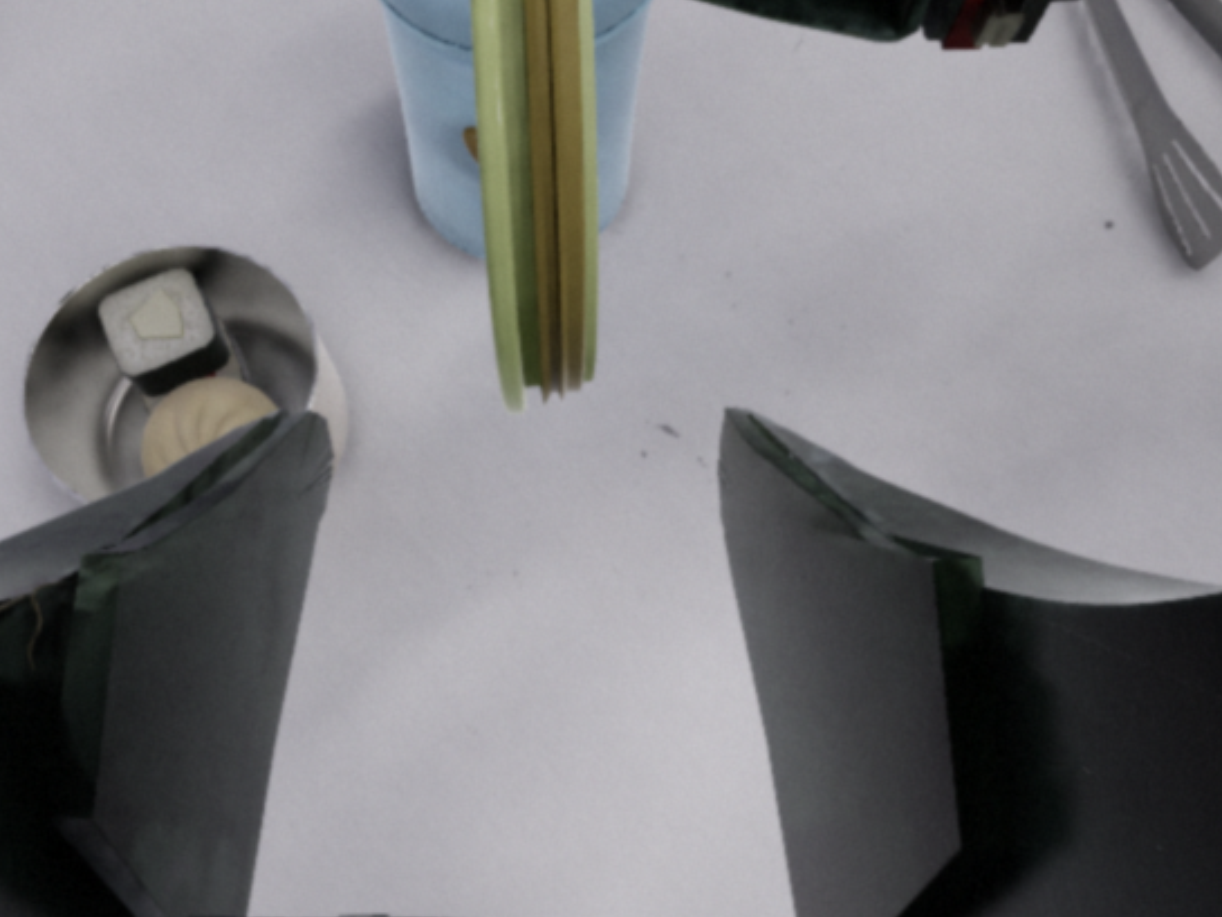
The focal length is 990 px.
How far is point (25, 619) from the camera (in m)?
0.072
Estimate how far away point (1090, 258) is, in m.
0.473
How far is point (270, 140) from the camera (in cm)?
50.3
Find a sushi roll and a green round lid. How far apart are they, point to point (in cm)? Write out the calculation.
Sushi roll: pixel (153, 344), depth ≈ 39.7 cm
Green round lid: pixel (537, 43), depth ≈ 13.8 cm
Offset in the image plane ≈ 15.4 cm
Depth offset = 39.7 − 13.8 = 25.9 cm
Total distance = √(offset in the image plane² + depth offset²) = √(15.4² + 25.9²) = 30.1 cm
